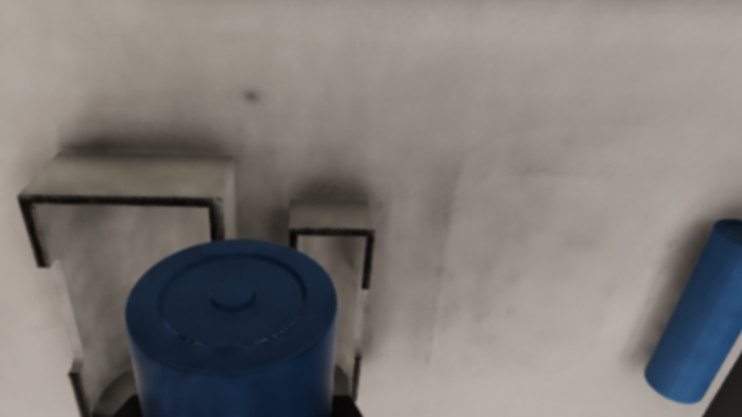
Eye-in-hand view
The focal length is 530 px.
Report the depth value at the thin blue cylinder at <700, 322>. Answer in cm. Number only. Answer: 13
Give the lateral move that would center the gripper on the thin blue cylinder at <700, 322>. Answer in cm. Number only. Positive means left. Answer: -11
